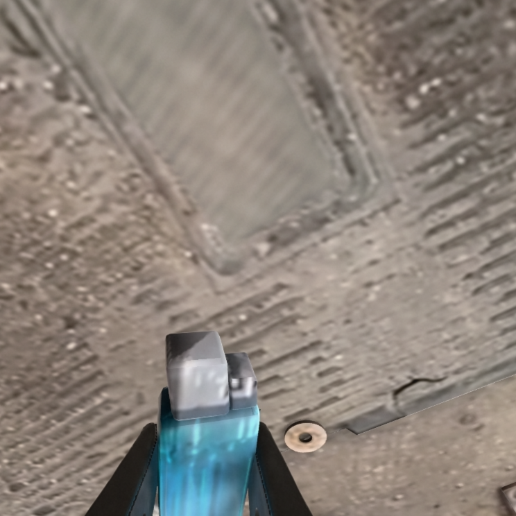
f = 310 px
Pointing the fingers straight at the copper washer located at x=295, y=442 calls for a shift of 37 mm right and 44 mm down.
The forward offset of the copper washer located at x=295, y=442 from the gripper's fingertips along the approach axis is 30 mm.
